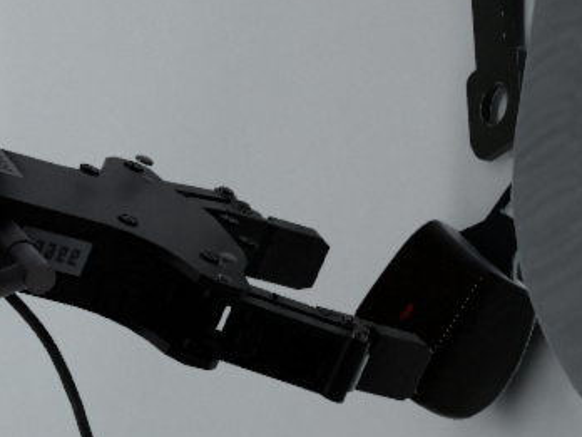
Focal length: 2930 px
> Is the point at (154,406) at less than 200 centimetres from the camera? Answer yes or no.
Yes.
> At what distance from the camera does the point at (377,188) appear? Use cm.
About 96.1 centimetres.
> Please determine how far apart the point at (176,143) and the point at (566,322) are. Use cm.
About 59.2 centimetres.
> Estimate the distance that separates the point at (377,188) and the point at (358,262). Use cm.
About 2.5 centimetres.
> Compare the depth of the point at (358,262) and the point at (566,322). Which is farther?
The point at (358,262).
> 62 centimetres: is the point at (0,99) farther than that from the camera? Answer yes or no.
Yes.
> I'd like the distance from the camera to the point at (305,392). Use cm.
About 97.2 centimetres.
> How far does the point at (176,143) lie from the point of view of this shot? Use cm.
About 110.0 centimetres.
